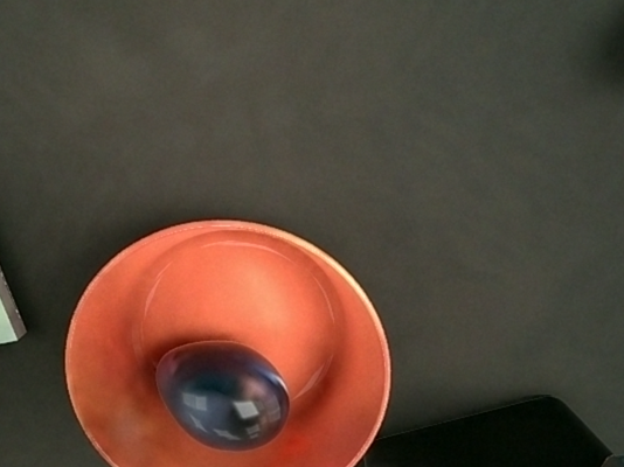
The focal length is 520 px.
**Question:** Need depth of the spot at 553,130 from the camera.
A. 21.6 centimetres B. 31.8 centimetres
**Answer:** A.

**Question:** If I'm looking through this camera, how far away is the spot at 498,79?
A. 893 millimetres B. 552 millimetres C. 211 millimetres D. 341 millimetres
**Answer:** C.

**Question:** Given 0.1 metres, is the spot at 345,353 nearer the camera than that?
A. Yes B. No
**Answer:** B.

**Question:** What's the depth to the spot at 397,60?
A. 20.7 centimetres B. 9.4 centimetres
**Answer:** A.

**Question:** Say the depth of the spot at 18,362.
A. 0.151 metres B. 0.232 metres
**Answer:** B.

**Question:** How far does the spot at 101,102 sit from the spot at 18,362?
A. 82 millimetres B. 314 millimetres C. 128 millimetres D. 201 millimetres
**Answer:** C.

